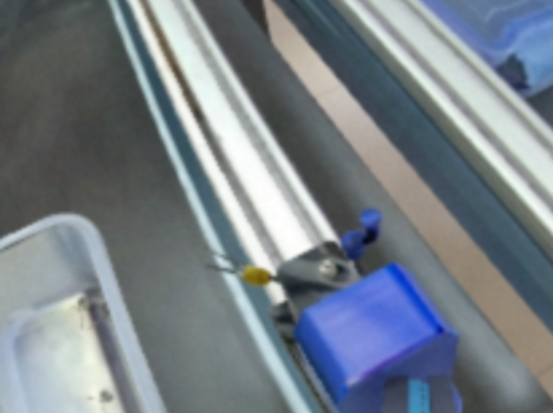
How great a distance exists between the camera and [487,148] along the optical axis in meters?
0.274

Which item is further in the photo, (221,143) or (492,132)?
(221,143)

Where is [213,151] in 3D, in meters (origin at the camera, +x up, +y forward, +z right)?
(0.026, 0.306, -0.031)

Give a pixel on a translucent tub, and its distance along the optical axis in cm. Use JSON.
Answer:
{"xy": [14, 358], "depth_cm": 29.2}

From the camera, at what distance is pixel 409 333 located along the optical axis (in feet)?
0.500

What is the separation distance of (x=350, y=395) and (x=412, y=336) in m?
0.022

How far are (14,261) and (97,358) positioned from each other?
0.059 meters

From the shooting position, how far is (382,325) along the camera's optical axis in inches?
6.11

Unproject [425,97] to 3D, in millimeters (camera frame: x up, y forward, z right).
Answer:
(55, 307, 75)

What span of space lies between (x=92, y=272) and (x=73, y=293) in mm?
21

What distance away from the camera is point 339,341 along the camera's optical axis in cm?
15.5

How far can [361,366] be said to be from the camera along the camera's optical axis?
0.150 m

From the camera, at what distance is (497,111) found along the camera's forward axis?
0.286 m

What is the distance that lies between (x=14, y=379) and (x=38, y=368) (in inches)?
0.57

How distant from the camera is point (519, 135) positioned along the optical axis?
27.5cm

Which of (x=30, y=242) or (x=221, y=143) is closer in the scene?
(x=30, y=242)

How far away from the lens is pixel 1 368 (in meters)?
0.291
